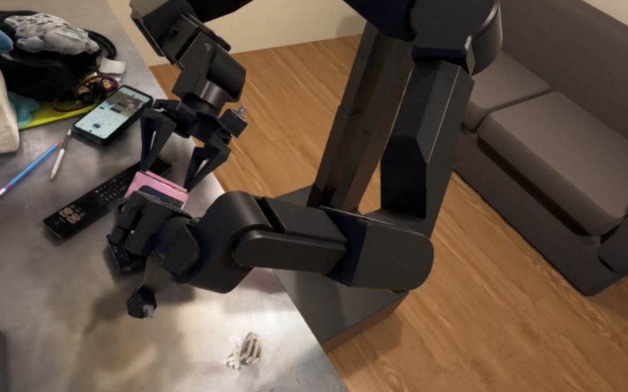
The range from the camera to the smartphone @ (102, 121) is 81.3 centimetres.
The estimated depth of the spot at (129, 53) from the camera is 100.9 centimetres.
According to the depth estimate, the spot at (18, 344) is 53.6 centimetres from the camera.
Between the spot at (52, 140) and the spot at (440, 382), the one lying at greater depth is the spot at (440, 382).
